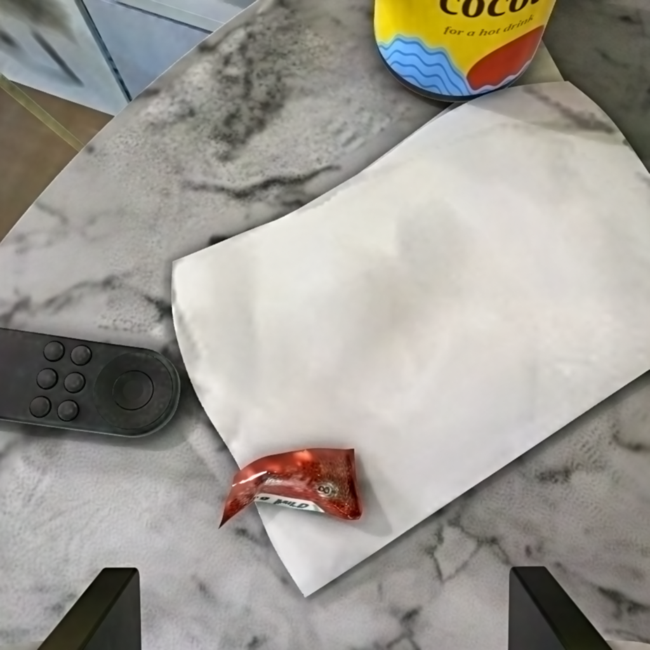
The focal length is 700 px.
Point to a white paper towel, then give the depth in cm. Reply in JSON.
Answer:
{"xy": [400, 353], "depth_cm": 30.3}

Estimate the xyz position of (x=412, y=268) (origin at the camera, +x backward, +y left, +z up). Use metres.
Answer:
(-0.314, -0.039, 0.025)

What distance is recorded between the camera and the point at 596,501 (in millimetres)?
287

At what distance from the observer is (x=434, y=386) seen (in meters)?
0.299

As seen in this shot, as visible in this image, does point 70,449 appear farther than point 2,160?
No

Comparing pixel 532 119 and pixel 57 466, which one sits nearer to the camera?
pixel 57 466

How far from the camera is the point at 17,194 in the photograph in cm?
117.8

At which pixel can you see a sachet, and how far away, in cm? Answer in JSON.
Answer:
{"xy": [305, 470], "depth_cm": 26.6}

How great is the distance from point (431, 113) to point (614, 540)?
8.20 inches

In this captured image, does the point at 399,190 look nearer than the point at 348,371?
No

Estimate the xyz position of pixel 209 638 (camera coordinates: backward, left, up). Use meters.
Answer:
(-0.277, 0.045, -0.123)

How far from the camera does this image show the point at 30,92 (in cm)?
123.5

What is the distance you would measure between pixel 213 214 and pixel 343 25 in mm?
121

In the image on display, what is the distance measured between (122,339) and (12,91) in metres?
0.704

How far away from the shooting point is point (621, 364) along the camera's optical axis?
295mm

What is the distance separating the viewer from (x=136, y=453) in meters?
0.299

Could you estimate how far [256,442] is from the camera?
292 millimetres

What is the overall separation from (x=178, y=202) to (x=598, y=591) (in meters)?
0.247

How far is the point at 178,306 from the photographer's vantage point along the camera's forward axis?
30.6cm
